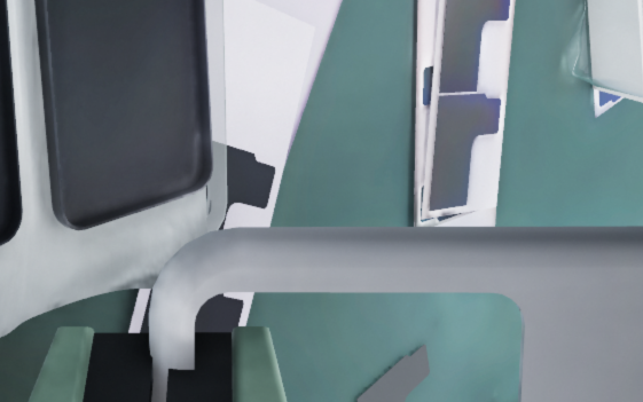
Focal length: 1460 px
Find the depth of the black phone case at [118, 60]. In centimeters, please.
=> ~55.6cm.
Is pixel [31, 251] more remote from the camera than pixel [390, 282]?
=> Yes.
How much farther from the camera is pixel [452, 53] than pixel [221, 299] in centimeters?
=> ~12.5cm.
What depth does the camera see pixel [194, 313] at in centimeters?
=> ~17.0cm.
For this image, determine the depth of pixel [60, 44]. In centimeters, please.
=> ~53.3cm.
